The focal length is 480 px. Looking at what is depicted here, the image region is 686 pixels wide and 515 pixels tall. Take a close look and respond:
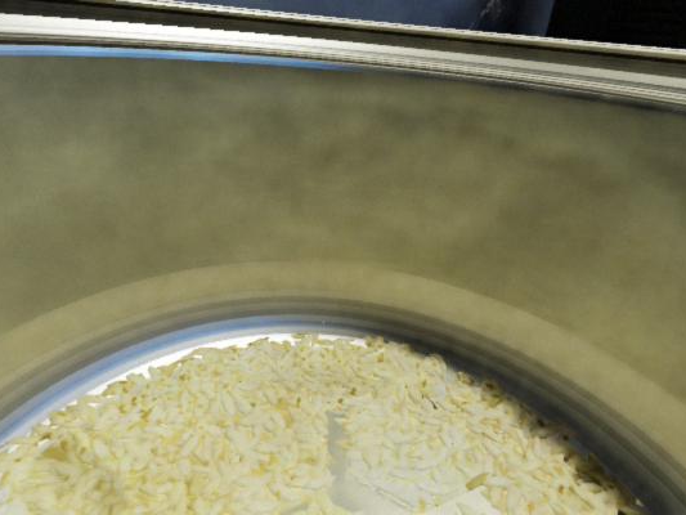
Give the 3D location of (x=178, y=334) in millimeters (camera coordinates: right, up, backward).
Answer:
(-48, -22, -137)

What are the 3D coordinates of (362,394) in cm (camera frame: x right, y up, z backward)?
(0.5, -3.7, -12.9)

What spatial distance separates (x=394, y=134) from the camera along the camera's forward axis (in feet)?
0.433

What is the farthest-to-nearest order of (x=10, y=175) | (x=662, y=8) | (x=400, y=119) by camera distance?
(x=662, y=8), (x=400, y=119), (x=10, y=175)

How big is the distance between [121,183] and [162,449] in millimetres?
63

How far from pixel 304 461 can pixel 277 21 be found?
0.107m

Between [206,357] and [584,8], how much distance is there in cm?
84.5

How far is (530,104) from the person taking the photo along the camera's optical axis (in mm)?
119

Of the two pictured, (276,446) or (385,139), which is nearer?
(276,446)

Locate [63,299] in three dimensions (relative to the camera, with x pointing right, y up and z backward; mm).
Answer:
(-67, -10, -112)

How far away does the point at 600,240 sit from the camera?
0.117m

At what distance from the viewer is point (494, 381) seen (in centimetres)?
13.9

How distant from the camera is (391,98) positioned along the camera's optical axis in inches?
5.06

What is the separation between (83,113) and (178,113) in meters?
0.022

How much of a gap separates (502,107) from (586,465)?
3.49 inches

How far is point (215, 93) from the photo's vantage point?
11.9 centimetres

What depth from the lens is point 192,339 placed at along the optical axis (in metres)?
0.139

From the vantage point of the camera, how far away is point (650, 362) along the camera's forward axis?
112 mm

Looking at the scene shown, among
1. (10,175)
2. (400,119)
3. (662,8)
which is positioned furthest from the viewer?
(662,8)

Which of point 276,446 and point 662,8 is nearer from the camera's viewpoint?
point 276,446

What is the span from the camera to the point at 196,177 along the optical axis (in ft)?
0.411
